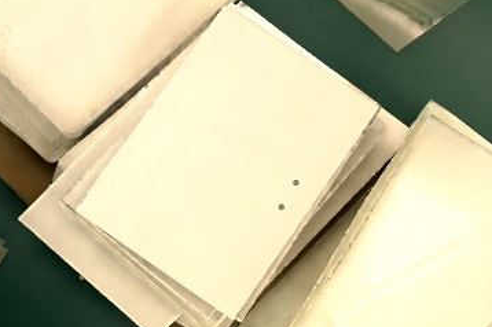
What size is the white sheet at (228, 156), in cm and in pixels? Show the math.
True size ≈ 23.7 cm
Edge pixels: (154, 265), (299, 55)
Size in the image = sqrt((299 - 154)^2 + (265 - 55)^2) = 255 px
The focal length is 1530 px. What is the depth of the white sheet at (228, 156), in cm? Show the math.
Depth = focal length * true size / size in the image = 1530 * 23.7 / 255 = 142.2 cm
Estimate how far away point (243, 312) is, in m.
1.368
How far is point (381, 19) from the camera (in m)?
1.562
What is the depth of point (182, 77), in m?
1.415
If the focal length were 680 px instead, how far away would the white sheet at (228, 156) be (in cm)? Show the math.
Depth = focal length * true size / size in the image = 680 * 23.7 / 255 = 63.2 cm
